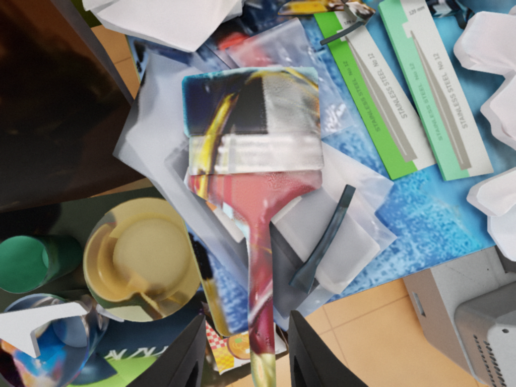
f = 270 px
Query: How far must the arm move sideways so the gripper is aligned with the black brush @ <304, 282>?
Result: Looks like 0.039 m right.
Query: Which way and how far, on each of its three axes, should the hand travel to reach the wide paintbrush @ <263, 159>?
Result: 0.009 m right, 0.041 m up and 0.115 m forward in the hand's frame.
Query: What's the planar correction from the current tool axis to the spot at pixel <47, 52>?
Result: Go 0.149 m left and 0.116 m up.
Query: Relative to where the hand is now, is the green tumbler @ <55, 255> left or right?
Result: For the green tumbler, it's left.
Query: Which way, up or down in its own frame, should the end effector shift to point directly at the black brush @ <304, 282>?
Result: In the tool frame, pointing straight at the black brush @ <304, 282> requires the gripper to move down.
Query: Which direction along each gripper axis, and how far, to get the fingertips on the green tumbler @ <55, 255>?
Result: In the end effector's own frame, reaching the green tumbler @ <55, 255> takes a move of 0.313 m left, 0.147 m down and 0.285 m forward.
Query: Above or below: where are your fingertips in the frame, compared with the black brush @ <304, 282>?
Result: In the frame, the fingertips are below the black brush @ <304, 282>.
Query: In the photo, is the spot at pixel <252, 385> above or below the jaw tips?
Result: In the photo, the spot at pixel <252, 385> is below the jaw tips.
